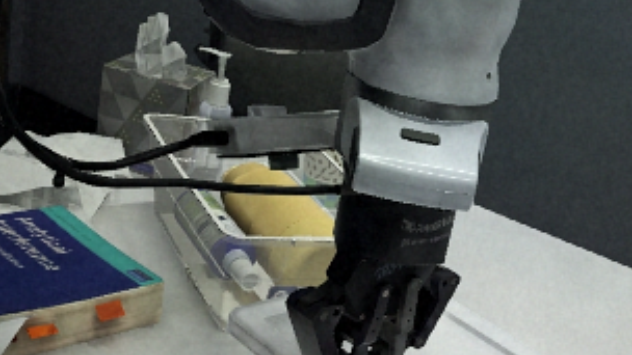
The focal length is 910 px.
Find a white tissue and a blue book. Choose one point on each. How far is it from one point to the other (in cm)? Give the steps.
White tissue: pixel (173, 63), depth ≈ 116.8 cm
Blue book: pixel (17, 266), depth ≈ 81.7 cm
Gap in the image plane ≈ 27.9 cm
Depth gap = 116.8 - 81.7 = 35.1 cm
Distance = sqrt(gap in the image plane^2 + depth gap^2) = sqrt(27.9^2 + 35.1^2) = 44.8 cm
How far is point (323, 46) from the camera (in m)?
0.48
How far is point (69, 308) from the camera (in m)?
0.78
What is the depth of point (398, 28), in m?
0.48
